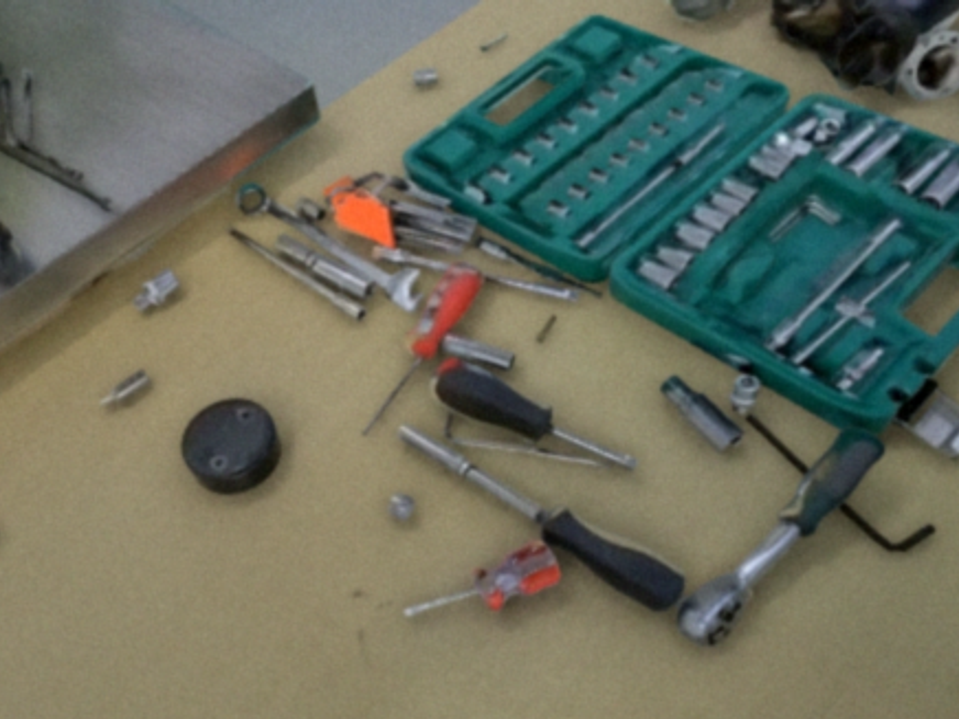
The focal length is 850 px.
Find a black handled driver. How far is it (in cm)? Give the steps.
Location: (474, 385)
Edge pixels: (433, 372), (629, 470)
Size in pixels = √((629 - 433)² + (470 - 372)²) = 219 px
Real size ≈ 13.0 cm
Distance = focal length × real size / size in pixels = 850 × 13.0 / 219 = 50.5 cm
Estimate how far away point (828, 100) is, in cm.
61.7
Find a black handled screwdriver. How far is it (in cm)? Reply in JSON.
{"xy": [627, 566], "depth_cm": 44.3}
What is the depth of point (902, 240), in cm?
54.2
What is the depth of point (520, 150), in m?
0.639
